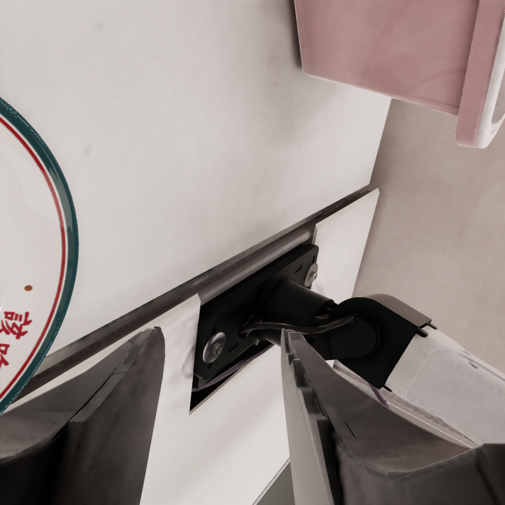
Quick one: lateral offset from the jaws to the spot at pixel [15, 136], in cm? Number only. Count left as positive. 8.1
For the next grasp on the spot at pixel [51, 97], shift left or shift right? left
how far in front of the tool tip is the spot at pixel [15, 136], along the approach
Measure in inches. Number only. 3.2
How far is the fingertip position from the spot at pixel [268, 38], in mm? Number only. 267
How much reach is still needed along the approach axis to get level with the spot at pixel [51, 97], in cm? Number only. 12.5
